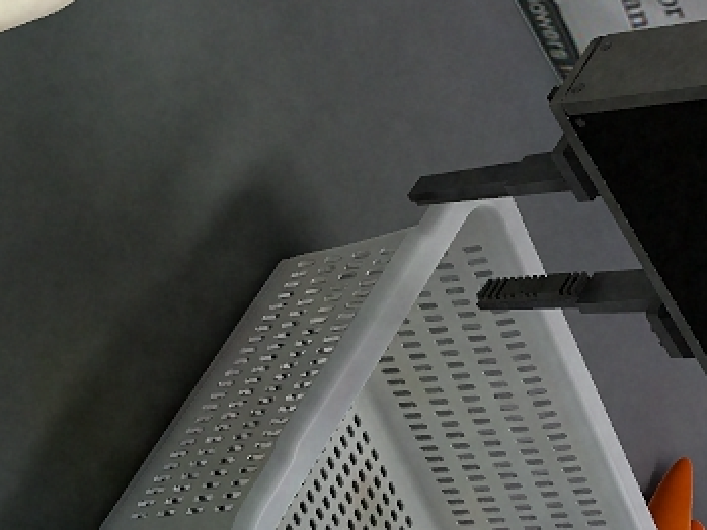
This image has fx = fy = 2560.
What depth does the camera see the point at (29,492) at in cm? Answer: 104.7 centimeters.
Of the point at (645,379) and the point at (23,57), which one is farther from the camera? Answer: The point at (645,379).
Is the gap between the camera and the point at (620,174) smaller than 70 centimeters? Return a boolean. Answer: False
